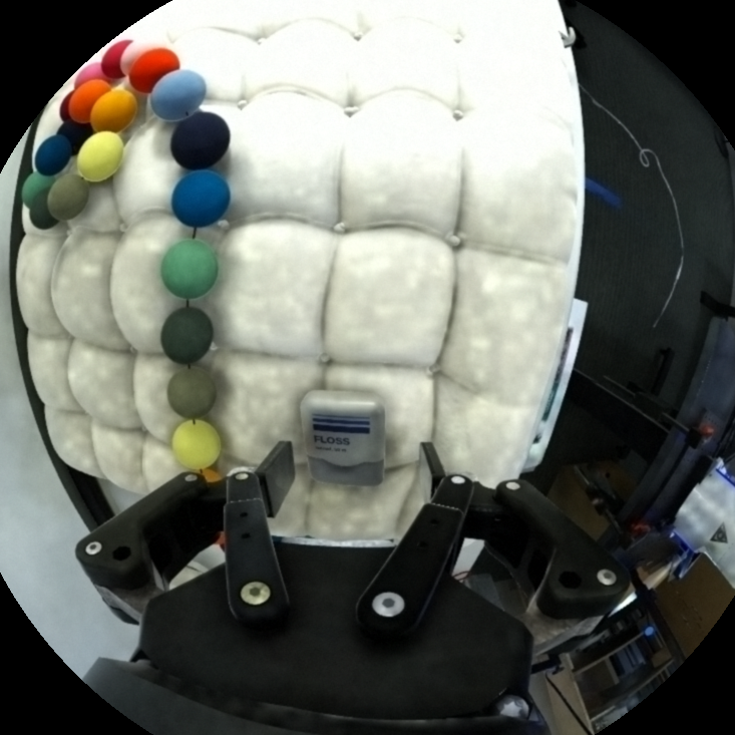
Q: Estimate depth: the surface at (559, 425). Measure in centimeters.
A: 108.9 cm
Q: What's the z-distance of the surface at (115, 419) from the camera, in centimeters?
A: 14.8 cm
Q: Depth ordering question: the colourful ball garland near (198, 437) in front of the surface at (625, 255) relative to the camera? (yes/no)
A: yes
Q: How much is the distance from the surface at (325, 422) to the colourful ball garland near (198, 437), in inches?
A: 2.9 in
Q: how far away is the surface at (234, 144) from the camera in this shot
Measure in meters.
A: 0.100 m
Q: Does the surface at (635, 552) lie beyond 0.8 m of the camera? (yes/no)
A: no
